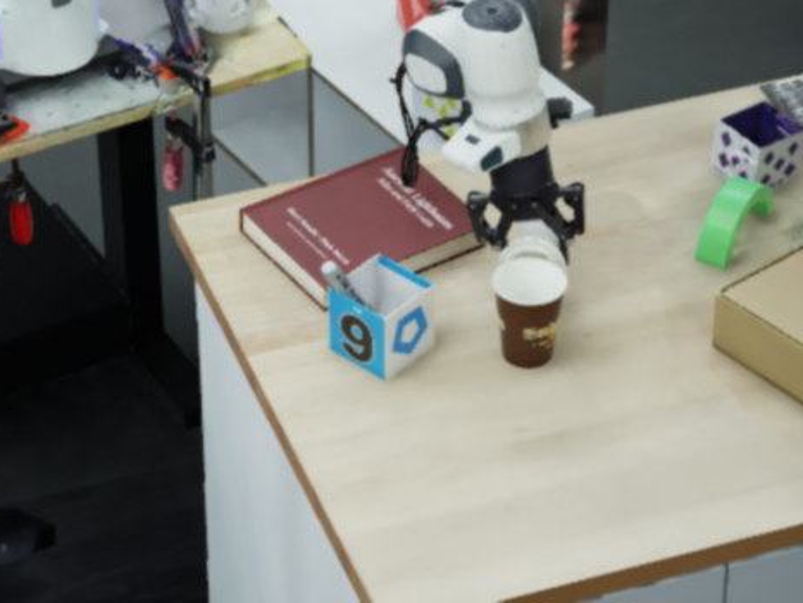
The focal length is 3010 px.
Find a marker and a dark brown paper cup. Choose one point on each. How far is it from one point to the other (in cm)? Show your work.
Marker: pixel (336, 281), depth ≈ 352.3 cm
Dark brown paper cup: pixel (536, 312), depth ≈ 350.1 cm
Difference across the image ≈ 23.5 cm
Depth difference = 352.3 - 350.1 = 2.2 cm
Total distance = √(difference across the image² + depth difference²) = √(23.5² + 2.2²) = 23.6 cm
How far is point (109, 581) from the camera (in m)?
4.559
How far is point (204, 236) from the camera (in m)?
3.785
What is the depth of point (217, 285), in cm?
370.5
